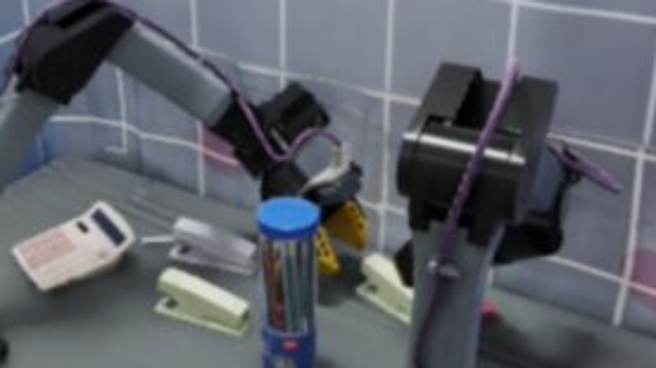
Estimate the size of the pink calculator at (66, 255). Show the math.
Physical size ≈ 14.7 cm
Edge pixels: (28, 276), (127, 223)
Apparent size = √((127 − 28)² + (276 − 223)²) = 112 px
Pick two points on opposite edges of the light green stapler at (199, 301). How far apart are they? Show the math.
Physical size ≈ 11.9 cm
Edge pixels: (157, 288), (249, 318)
Apparent size = √((249 − 157)² + (318 − 288)²) = 97 px
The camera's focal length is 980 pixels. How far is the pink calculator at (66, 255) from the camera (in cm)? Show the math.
Distance = focal length × physical size / apparent size = 980 × 14.7 / 112 = 128.6 cm
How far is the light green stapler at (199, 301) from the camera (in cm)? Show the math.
Distance = focal length × physical size / apparent size = 980 × 11.9 / 97 = 120.2 cm
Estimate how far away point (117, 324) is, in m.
1.201
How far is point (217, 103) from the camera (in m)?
1.184
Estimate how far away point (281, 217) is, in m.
1.034
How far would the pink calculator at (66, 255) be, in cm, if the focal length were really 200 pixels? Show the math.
Distance = focal length × physical size / apparent size = 200 × 14.7 / 112 = 26.2 cm
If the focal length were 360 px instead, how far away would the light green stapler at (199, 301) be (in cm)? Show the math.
Distance = focal length × physical size / apparent size = 360 × 11.9 / 97 = 44.2 cm
